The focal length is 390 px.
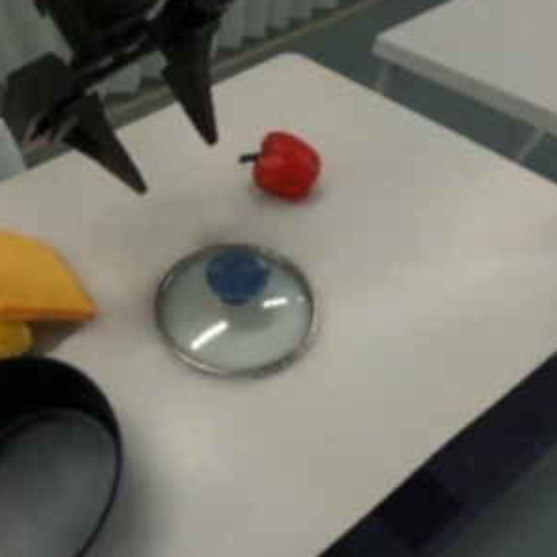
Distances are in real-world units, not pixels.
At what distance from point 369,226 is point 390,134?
192mm

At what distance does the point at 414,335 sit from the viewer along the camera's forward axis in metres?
0.440

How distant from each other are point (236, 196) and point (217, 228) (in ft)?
0.207

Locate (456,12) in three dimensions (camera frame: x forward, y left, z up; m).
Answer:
(0.938, -0.279, 0.457)

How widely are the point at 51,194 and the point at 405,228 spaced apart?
1.496ft

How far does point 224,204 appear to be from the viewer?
1.749 ft

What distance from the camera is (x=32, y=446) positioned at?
0.286m

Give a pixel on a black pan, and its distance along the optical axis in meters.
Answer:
(14, 488), 0.260 meters

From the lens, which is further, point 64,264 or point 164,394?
point 64,264

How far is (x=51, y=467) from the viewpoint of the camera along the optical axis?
0.913ft

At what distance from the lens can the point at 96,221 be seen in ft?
1.588

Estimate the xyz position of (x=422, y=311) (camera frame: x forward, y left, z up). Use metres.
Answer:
(0.462, -0.133, -0.044)

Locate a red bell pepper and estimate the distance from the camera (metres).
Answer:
(277, 166), 0.513 metres

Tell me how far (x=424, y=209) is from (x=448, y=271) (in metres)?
0.099

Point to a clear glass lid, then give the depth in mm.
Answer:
[224, 294], 374 mm

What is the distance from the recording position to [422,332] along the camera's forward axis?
44.4 centimetres

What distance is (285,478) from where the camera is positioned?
0.319 metres

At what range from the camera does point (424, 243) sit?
528 millimetres

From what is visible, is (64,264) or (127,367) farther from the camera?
(64,264)

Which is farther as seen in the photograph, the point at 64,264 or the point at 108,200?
the point at 108,200
